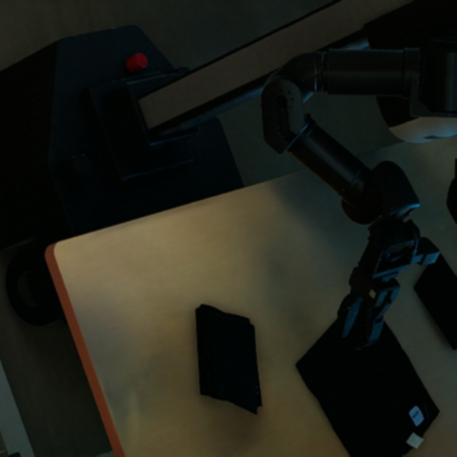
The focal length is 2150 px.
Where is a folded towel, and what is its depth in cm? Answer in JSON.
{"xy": [236, 342], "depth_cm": 412.1}
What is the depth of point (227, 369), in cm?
406.9
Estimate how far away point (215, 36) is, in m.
5.532
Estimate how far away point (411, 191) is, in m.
3.974
